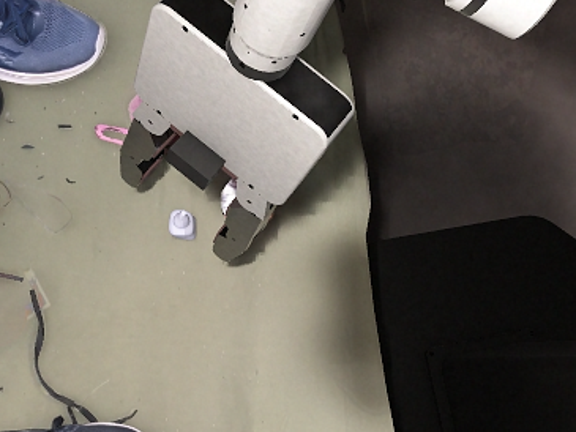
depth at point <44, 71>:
87.7 cm
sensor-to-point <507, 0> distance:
37.8 cm
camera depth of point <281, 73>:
52.1 cm
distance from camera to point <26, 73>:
87.7 cm
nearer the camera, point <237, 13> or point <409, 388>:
point <237, 13>
